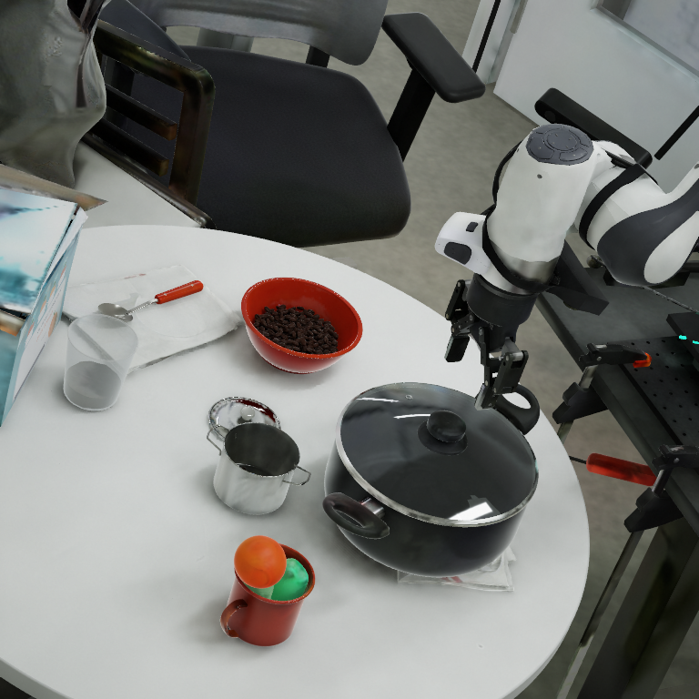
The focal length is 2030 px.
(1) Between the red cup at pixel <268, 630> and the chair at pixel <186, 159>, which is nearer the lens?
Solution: the red cup
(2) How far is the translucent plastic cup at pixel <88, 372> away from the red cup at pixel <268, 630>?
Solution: 0.41 m
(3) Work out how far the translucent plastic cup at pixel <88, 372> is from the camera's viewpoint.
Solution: 2.44 m
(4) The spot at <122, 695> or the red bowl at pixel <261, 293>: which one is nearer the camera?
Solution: the spot at <122, 695>
